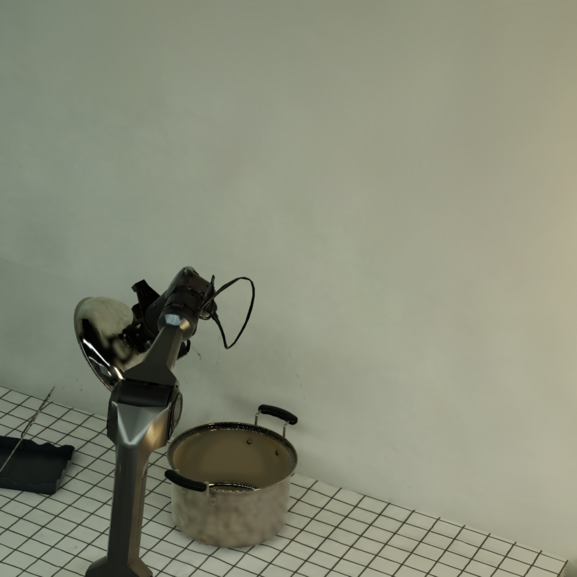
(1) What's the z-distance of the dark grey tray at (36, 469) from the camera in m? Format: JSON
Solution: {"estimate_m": 2.78}
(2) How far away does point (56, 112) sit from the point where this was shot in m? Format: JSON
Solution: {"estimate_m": 2.76}
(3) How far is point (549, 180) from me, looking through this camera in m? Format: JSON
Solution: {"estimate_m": 2.41}
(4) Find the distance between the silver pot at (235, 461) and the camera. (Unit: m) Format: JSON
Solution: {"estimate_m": 2.76}
